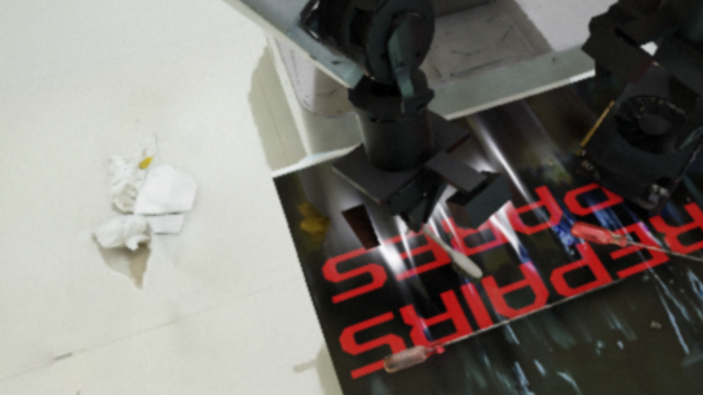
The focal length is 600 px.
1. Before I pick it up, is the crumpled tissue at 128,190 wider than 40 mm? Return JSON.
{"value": true}
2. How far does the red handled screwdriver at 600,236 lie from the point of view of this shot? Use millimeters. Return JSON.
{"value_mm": 613}
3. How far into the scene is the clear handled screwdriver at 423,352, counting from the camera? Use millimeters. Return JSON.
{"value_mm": 553}
